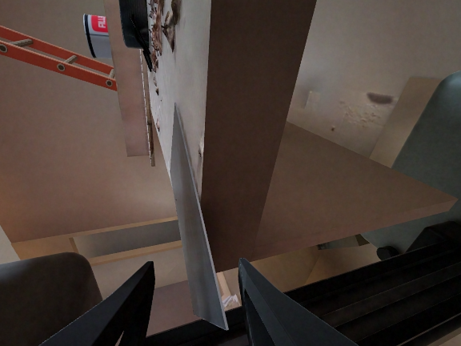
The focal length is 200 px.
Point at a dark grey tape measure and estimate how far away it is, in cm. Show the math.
Pixel: (134, 30)
Edge pixels: (123, 37), (148, 34)
Apparent span = √((148 - 123)² + (37 - 34)²) = 25 px
Physical span ≈ 4.0 cm
Distance from the camera = focal length × physical span / apparent span = 200 × 4.0 / 25 = 32.0 cm
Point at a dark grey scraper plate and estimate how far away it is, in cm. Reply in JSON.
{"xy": [193, 247], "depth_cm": 12.6}
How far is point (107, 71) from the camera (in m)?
1.47
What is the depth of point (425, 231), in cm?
40.0
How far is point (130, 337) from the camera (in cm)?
8.1
